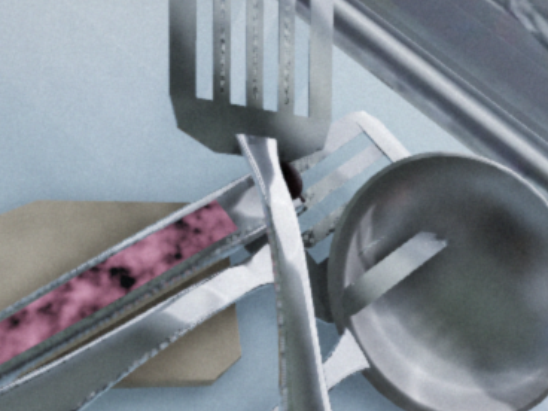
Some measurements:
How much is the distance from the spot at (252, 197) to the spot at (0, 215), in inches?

3.6 in

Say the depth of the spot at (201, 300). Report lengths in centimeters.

19.7 cm

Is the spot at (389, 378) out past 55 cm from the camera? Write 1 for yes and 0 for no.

0

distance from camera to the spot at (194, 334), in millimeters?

213 mm

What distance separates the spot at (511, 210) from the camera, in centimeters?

25.4 cm

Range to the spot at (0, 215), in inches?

8.4 in

